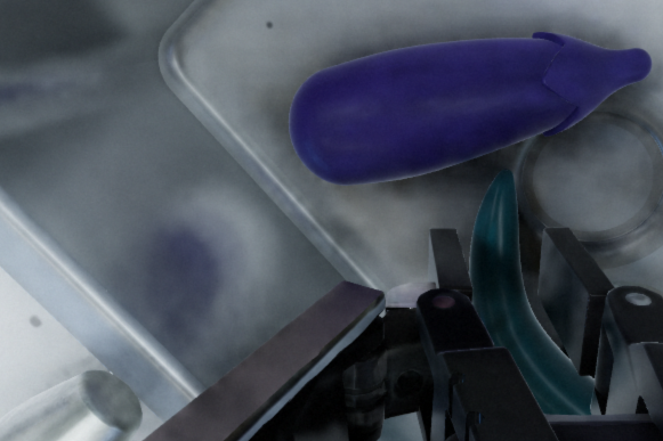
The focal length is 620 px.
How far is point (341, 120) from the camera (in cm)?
14.2
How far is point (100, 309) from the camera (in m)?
0.121
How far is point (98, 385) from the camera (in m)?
0.104
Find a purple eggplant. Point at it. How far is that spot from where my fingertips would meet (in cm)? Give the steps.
Where the fingertips would meet: pixel (497, 253), depth ≈ 16.8 cm
Purple eggplant: pixel (496, 79), depth ≈ 13.6 cm
Ahead = object depth - fingertip depth = 13.6 - 16.8 = -3.2 cm
Right of the fingertips ≈ -0.6 cm
Down from the fingertips ≈ -4.1 cm
Distance = √(ahead² + right² + down²) = √((-3.2)² + (-0.6)² + (-4.1)²) = 5.2 cm
